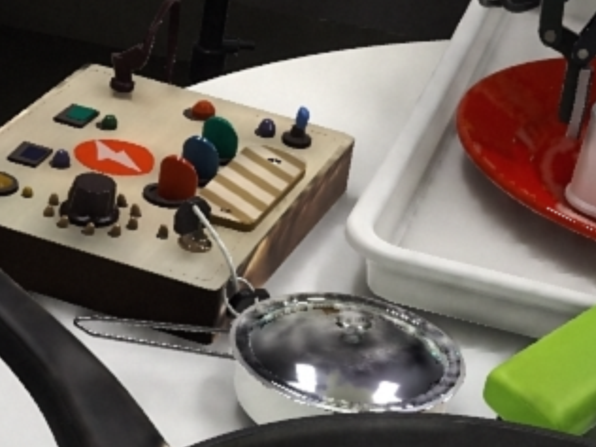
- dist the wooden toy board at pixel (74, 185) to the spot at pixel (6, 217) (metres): 0.03
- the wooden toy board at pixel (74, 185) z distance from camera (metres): 0.96
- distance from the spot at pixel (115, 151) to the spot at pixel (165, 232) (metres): 0.09
